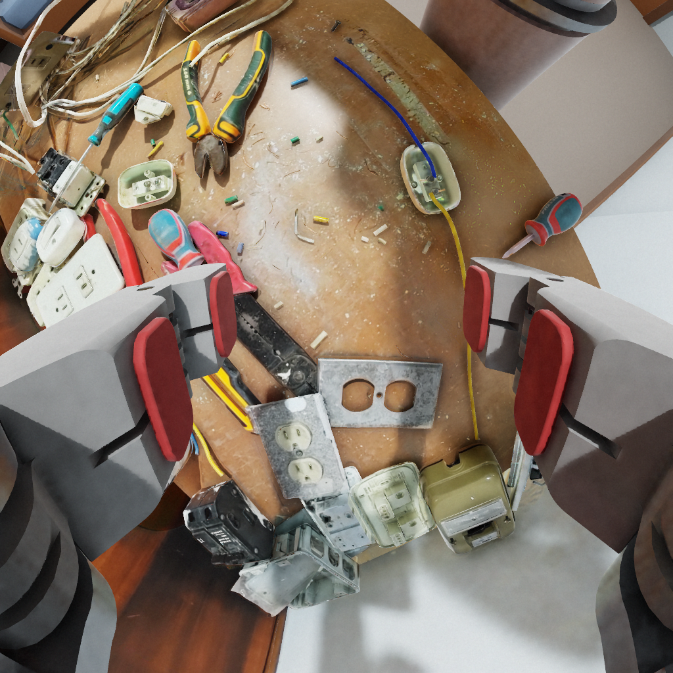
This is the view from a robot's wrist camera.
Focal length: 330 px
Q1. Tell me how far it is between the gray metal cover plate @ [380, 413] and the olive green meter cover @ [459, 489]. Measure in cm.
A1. ~10.9 cm

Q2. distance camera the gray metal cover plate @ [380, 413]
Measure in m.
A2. ~0.308 m

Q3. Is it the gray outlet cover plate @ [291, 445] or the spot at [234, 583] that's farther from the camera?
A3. the spot at [234, 583]

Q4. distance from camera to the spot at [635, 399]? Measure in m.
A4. ~0.035 m

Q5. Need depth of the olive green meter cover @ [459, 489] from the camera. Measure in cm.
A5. ~27.4 cm

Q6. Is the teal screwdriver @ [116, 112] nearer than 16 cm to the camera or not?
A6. no

